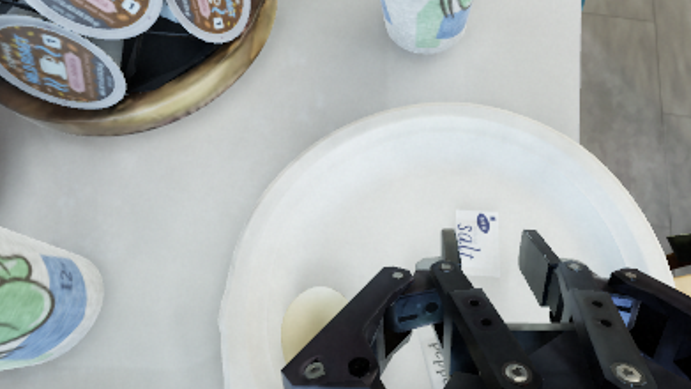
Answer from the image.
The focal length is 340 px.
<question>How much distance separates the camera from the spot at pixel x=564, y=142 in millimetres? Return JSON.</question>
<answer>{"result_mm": 170}</answer>
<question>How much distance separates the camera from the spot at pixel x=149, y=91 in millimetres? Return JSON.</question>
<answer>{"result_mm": 245}</answer>
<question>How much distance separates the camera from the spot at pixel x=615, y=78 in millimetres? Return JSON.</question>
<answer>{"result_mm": 1132}</answer>
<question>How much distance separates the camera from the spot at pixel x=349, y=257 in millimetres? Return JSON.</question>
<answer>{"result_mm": 193}</answer>
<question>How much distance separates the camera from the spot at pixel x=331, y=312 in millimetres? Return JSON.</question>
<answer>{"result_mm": 180}</answer>
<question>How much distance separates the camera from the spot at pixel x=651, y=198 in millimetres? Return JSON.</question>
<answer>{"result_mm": 924}</answer>
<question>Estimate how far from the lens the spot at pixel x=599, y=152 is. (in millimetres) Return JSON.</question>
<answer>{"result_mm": 1029}</answer>
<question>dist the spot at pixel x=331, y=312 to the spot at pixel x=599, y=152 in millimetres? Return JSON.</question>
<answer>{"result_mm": 1266}</answer>
